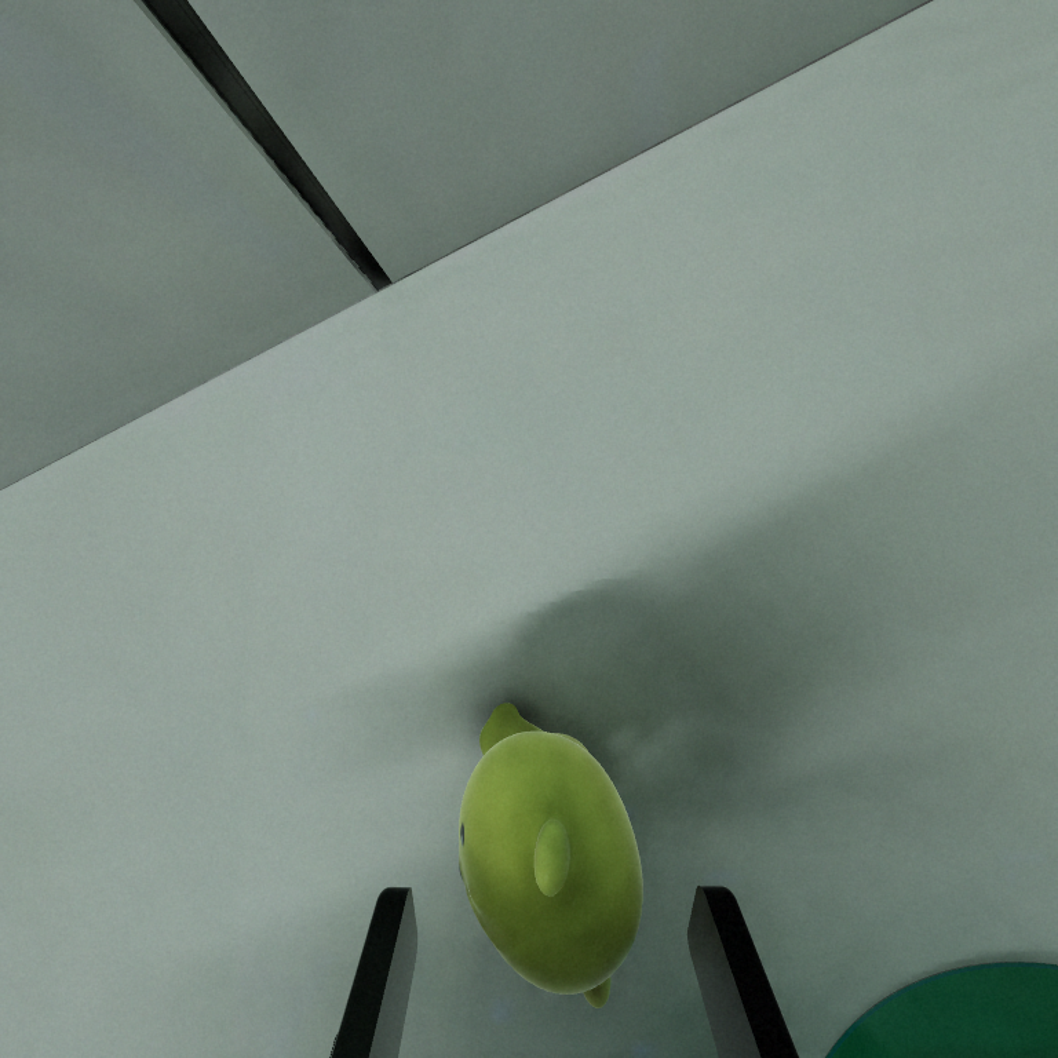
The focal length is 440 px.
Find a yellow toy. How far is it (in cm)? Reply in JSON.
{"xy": [517, 853], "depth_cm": 8.0}
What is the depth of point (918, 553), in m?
0.144
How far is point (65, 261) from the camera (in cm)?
11.3
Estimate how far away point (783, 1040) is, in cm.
6.8
